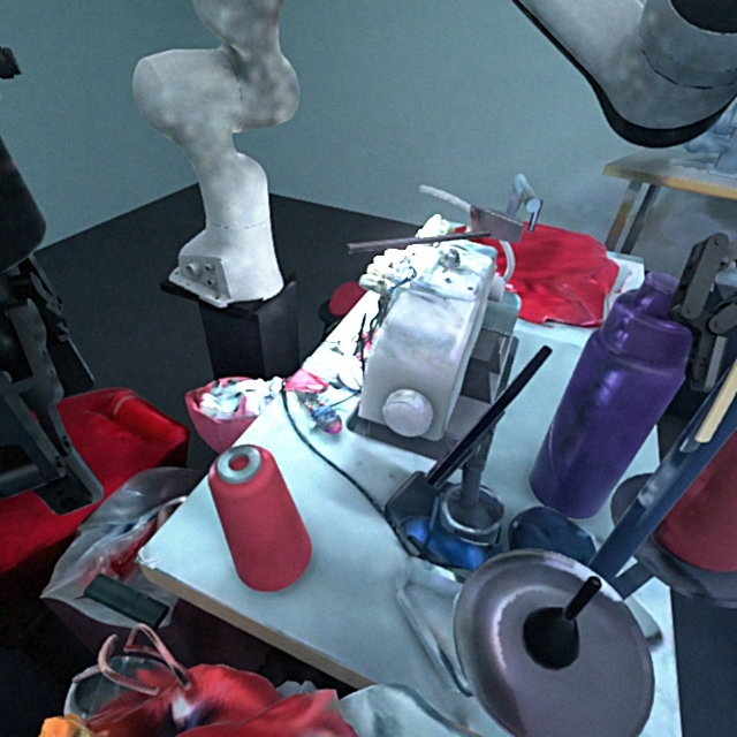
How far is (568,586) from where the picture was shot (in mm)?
300

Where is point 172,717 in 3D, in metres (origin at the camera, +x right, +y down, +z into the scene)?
(-0.130, 0.231, 0.301)

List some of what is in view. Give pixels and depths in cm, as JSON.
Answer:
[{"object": "red thread cone", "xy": [268, 547], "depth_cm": 40.9}, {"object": "thread snips", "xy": [333, 423], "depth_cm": 62.2}, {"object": "purple water bottle", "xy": [574, 461], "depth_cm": 49.6}, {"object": "metal thread stand", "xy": [555, 640], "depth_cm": 25.6}]

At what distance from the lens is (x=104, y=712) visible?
1.195 ft

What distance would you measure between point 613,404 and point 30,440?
45.1cm

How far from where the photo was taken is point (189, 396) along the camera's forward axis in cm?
82.1

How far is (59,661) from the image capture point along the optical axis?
894 millimetres

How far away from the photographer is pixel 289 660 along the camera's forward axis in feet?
3.481

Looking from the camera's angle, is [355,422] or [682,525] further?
[355,422]

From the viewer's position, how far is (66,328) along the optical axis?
26.6 centimetres

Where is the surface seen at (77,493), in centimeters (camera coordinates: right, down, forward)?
(-13.4, 5.7, 20.9)

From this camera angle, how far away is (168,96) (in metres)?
0.611

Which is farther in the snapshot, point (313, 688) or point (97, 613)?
point (97, 613)

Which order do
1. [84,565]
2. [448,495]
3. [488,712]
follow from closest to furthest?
1. [488,712]
2. [448,495]
3. [84,565]

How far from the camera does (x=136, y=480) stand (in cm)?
83.6

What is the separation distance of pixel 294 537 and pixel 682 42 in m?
0.483

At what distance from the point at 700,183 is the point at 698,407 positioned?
85.2cm

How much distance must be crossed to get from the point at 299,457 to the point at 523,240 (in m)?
0.803
